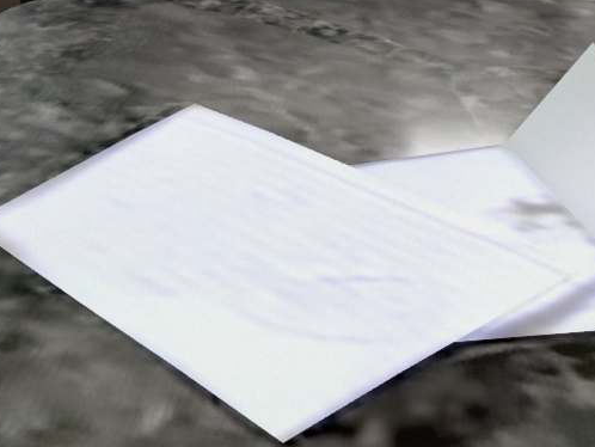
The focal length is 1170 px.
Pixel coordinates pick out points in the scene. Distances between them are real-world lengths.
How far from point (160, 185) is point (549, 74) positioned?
0.553 feet

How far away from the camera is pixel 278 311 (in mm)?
311

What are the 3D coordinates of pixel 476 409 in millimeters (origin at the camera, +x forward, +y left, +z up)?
(277, -42, -44)

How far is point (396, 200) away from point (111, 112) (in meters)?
0.125

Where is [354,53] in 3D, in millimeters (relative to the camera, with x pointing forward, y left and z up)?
(480, -23, 69)

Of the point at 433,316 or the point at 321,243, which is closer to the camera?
the point at 433,316

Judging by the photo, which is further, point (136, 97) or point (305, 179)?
point (136, 97)

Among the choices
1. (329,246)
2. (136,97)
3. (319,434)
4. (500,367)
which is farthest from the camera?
(136,97)

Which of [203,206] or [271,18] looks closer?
[203,206]

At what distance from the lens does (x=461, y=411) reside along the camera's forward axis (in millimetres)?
276

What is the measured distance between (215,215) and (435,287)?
0.076 meters

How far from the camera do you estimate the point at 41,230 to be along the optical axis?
354 millimetres

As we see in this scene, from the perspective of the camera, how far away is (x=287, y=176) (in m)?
0.379

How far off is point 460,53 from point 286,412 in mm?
243

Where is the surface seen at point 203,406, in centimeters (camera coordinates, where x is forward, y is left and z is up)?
(27.9, 2.2, -4.4)

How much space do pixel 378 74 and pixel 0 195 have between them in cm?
15.9

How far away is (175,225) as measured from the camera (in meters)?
0.353

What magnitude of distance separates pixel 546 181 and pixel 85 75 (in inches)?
7.53

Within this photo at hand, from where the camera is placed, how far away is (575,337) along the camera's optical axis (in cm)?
30.2

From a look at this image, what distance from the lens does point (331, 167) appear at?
384 mm

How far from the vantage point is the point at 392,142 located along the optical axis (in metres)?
0.405

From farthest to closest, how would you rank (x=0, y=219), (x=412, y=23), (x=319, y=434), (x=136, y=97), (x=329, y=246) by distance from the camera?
(x=412, y=23) → (x=136, y=97) → (x=0, y=219) → (x=329, y=246) → (x=319, y=434)

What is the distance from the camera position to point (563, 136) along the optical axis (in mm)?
385
